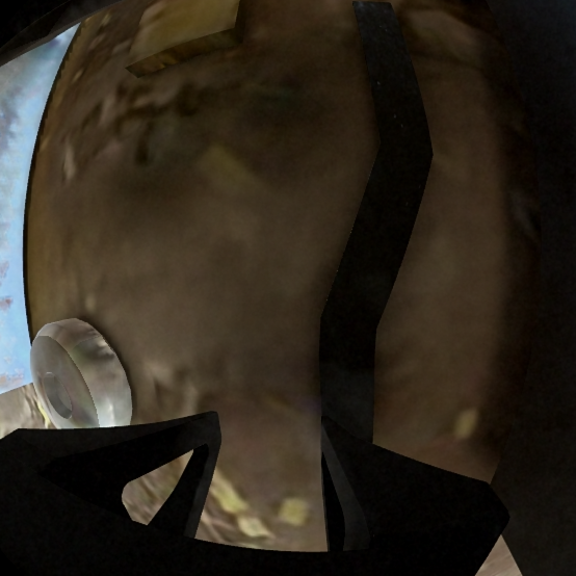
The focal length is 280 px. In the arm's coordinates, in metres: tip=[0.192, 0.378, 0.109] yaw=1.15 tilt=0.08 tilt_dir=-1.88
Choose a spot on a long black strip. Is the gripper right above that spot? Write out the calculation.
Long black strip: pixel (340, 322)
Spot straight below the gripper: (280, 399)
Offset right in the picture ≈ 0.025 m
Offset up in the picture ≈ 0.041 m
Picture right, in the arm's axes = (cos(yaw), sin(yaw)) = (cos(1.15), sin(1.15)) = (0.408, 0.913)
Picture up, in the arm's axes = (-sin(yaw), cos(yaw)) = (-0.913, 0.408)
Move = offset right × picture right + offset up × picture up = 0.025 × (0.408, 0.913) + 0.041 × (-0.913, 0.408) = (-0.027, 0.040) m
Goal = tip + move = (0.192, 0.378) + (-0.027, 0.040) = (0.165, 0.418) m
Length of the move = √((-0.027)² + 0.040²) = 0.048 m
Lined up (within 0.02 m)? 0.048 ≥ 0.02, so no
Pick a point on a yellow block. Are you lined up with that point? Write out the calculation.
Yellow block: pixel (165, 26)
Spot straight below the gripper: (280, 399)
Offset right in the picture ≈ -0.065 m
Offset up in the picture ≈ 0.196 m
Picture right, in the arm's axes = (cos(yaw), sin(yaw)) = (cos(1.15), sin(1.15)) = (0.408, 0.913)
Picture up, in the arm's axes = (-sin(yaw), cos(yaw)) = (-0.913, 0.408)
Move = offset right × picture right + offset up × picture up = -0.065 × (0.408, 0.913) + 0.196 × (-0.913, 0.408) = (-0.205, 0.021) m
Goal = tip + move = (0.192, 0.378) + (-0.205, 0.021) = (-0.013, 0.399) m
Length of the move = √((-0.205)² + 0.021²) = 0.206 m
Lined up (within 0.02 m)? 0.206 ≥ 0.02, so no
